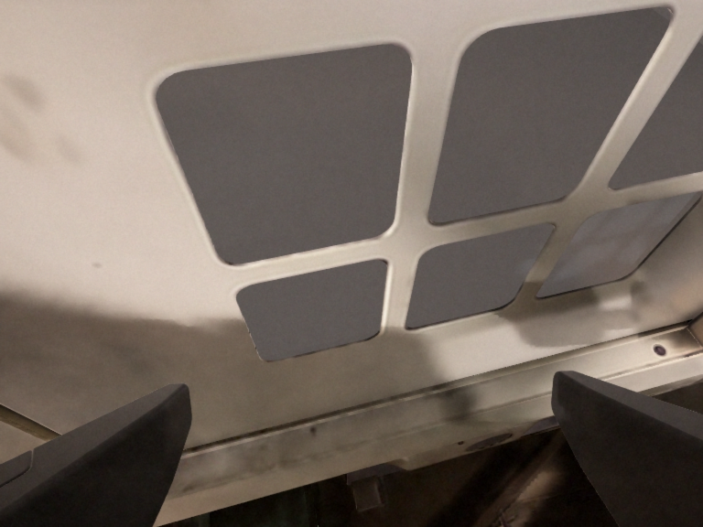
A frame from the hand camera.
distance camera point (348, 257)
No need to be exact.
~21 centimetres.
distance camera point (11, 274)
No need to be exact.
~16 centimetres.
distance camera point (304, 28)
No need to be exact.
~12 centimetres.
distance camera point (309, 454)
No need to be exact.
~37 centimetres.
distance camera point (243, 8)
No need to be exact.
~11 centimetres.
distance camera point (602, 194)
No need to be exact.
~22 centimetres.
